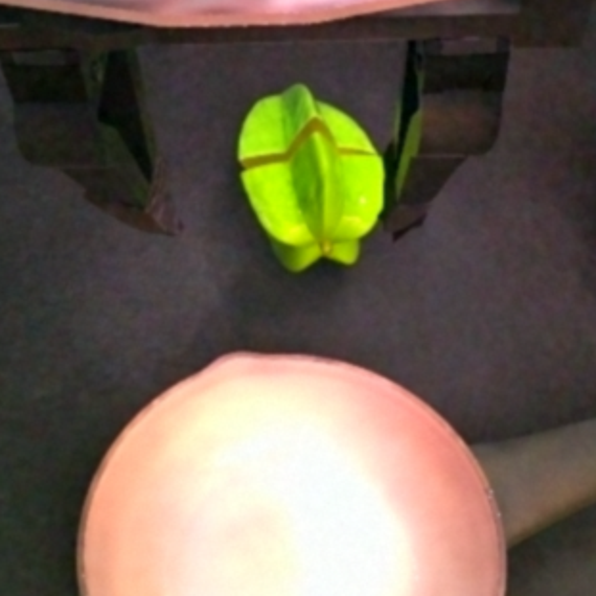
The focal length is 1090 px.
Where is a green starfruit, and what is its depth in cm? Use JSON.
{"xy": [292, 194], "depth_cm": 36.5}
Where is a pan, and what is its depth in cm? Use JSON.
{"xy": [328, 516], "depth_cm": 33.8}
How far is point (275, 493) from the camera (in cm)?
34.0
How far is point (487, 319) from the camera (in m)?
0.38
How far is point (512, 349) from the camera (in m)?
0.38
